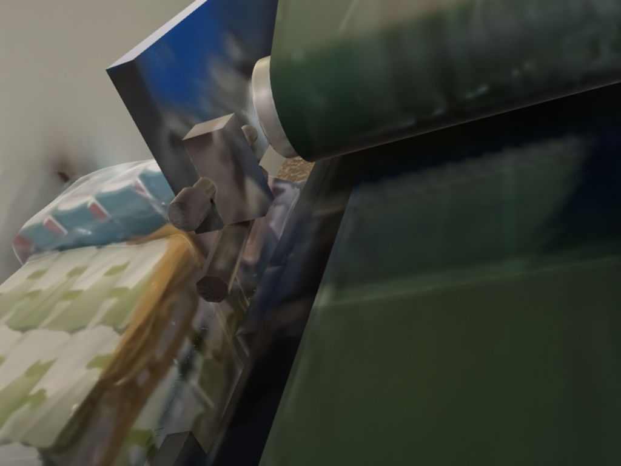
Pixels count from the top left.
Question: Where along the depth axis is the spot at [262, 213], counting from the camera?
Answer: 9.4 inches.

Question: Where along the depth axis is the spot at [267, 99], counting from the camera?
Answer: 10.6 inches.

Question: Where along the depth axis is the spot at [295, 195], counting from the camera?
Answer: 49.0 inches.

Question: Where along the depth axis is the spot at [500, 330], counting from the camera?
Answer: 8.3 inches.

Question: Where along the depth axis is the spot at [566, 398], counting from the camera?
Answer: 7.0 inches.

Question: Where along the depth axis is the spot at [412, 122], counting from the camera?
Answer: 9.7 inches.

